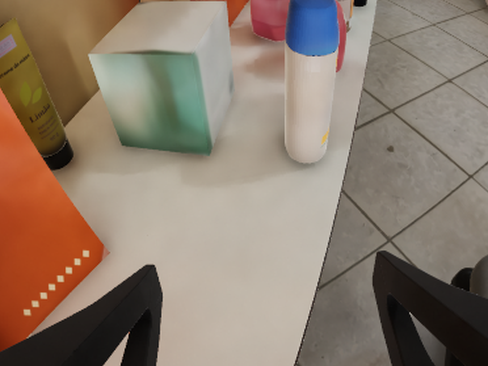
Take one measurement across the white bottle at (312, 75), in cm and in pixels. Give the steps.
Real size ≈ 3.6 cm
Endpoints: (284, 75), (335, 75)
Size in pixels = 335 - 284 = 51 px
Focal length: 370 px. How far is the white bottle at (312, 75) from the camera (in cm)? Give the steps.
Distance from the camera = focal length · real size / size in pixels = 370 · 3.6 / 51 = 26.1 cm
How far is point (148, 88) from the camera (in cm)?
27.7
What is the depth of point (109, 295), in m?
0.083
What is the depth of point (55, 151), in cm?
30.1
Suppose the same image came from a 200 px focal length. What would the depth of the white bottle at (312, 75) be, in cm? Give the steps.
Distance from the camera = focal length · real size / size in pixels = 200 · 3.6 / 51 = 14.1 cm
